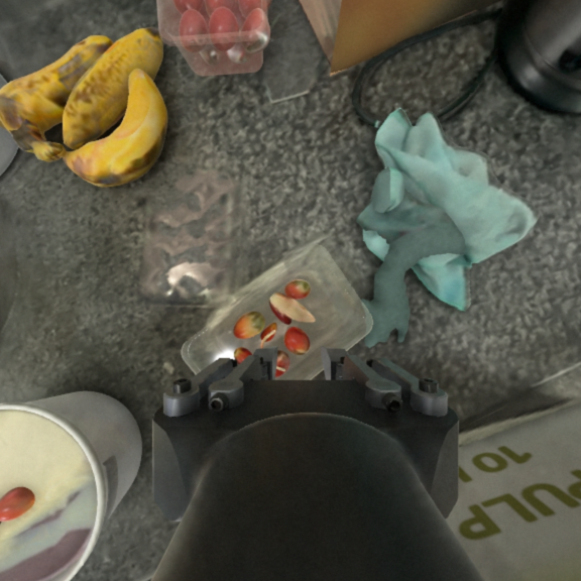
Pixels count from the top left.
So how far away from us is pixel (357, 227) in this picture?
Estimated at 23.5 cm.
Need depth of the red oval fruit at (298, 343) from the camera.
About 20.7 cm.
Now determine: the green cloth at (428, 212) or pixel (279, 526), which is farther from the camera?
The green cloth at (428, 212), by depth.
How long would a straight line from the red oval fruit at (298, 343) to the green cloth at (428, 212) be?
Straight line: 16.3 cm.
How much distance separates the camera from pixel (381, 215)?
I'd say 20.8 cm.
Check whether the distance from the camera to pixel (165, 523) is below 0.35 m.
Yes.
